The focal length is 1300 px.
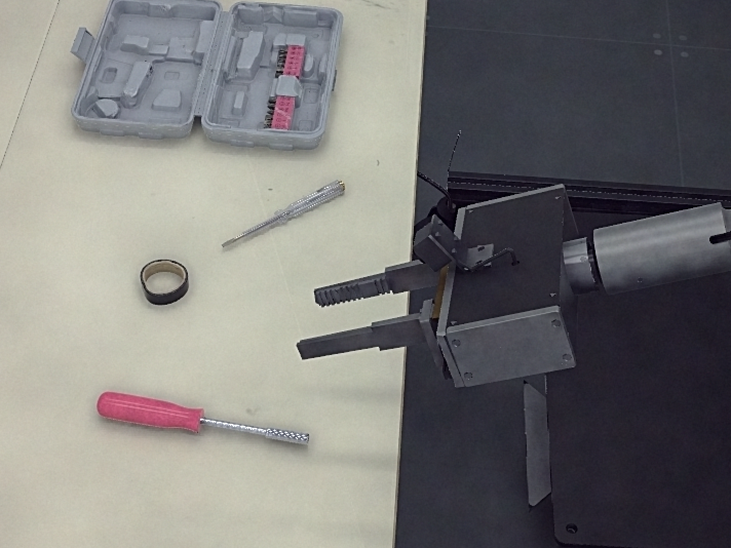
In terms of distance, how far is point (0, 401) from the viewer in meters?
1.055

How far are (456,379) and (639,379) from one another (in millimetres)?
805

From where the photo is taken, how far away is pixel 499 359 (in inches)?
31.58

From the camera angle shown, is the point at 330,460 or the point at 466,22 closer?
the point at 330,460

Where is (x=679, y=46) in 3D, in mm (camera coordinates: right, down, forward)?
(600, -436, 2507)

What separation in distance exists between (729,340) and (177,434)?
831 mm

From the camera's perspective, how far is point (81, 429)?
104.0 cm

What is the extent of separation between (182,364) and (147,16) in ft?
1.515

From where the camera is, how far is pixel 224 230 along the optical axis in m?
1.185

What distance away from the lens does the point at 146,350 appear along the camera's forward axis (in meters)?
1.093

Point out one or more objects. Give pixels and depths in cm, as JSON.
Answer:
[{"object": "grey tool case", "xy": [155, 86], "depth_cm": 130.4}, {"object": "clear test screwdriver", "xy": [310, 202], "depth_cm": 119.7}, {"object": "pink screwdriver", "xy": [127, 406], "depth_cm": 103.1}, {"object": "black tape roll", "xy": [175, 269], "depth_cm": 114.4}]

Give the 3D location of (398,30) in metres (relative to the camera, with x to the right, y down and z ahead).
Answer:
(0.035, -0.259, 1.378)

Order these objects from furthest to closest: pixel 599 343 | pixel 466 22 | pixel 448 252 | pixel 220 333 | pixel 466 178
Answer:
pixel 466 22, pixel 466 178, pixel 599 343, pixel 220 333, pixel 448 252

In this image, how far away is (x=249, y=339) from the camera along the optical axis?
1104mm

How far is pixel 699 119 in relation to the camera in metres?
2.374

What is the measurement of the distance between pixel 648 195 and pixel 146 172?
1072 mm

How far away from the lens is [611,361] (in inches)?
62.46
